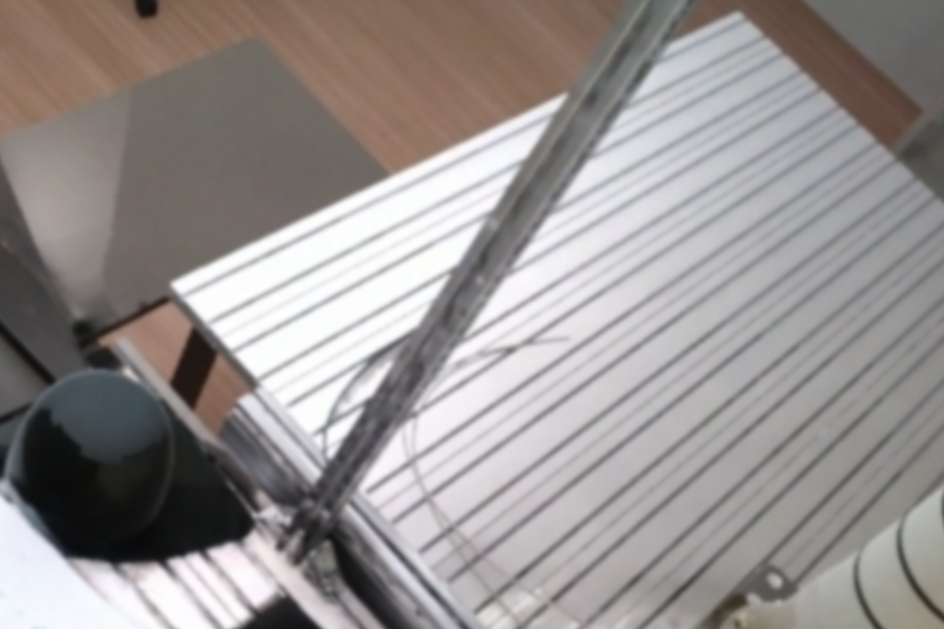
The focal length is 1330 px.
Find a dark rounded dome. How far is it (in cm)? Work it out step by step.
Location: (103, 505)
Edge pixels: (41, 396), (169, 561)
Apparent size = sqrt((169 - 41)^2 + (561 - 396)^2) = 209 px
Real size: about 20.1 cm
Distance from the camera = focal length * real size / apparent size = 1330 * 20.1 / 209 = 127.9 cm
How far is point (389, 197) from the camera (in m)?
1.562
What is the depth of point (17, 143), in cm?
150.8
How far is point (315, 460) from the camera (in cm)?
132.2
